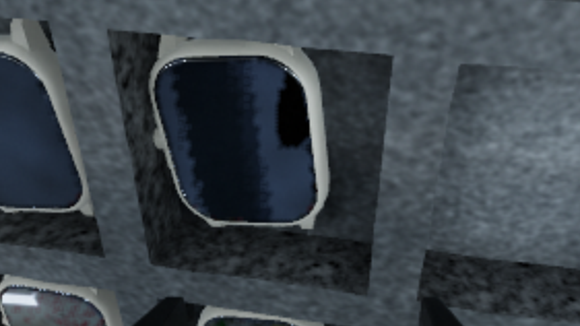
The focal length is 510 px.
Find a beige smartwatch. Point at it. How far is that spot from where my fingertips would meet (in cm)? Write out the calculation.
Where the fingertips would meet: at (303, 322), depth ≈ 9.3 cm
Beige smartwatch: at (232, 174), depth ≈ 12.3 cm
Ahead = object depth − fingertip depth = 12.3 − 9.3 = 3.0 cm
Right of the fingertips ≈ -1.9 cm
Down from the fingertips ≈ -2.6 cm
Straight-line distance = √(ahead² + right² + down²) = √(3.0² + (-1.9)² + (-2.6)²) = 4.4 cm
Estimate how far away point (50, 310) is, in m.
0.159
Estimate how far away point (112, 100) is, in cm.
10.8
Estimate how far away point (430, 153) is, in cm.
10.4
